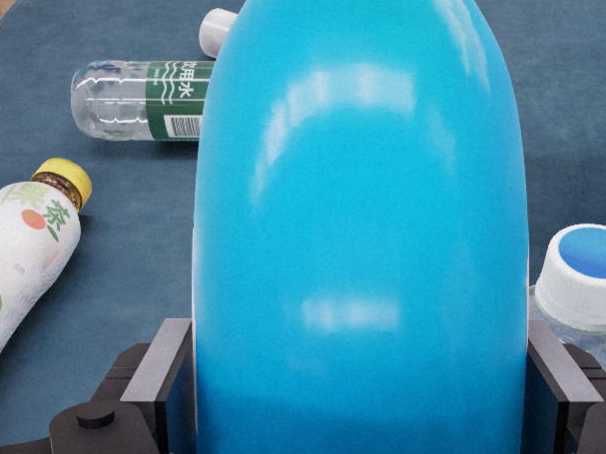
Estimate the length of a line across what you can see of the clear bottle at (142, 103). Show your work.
Actual span ≈ 6.2 cm
Edges: (142, 139), (143, 62)
Apparent span = √((143 - 142)² + (139 - 62)²) = 77 px
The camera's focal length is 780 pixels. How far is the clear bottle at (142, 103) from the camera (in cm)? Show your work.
Distance from the camera = focal length × actual span / apparent span = 780 × 6.2 / 77 = 62.8 cm
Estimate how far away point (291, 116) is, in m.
0.115
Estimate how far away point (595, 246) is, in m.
0.244
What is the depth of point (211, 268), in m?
0.121
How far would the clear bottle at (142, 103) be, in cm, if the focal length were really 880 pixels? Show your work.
Distance from the camera = focal length × actual span / apparent span = 880 × 6.2 / 77 = 70.9 cm
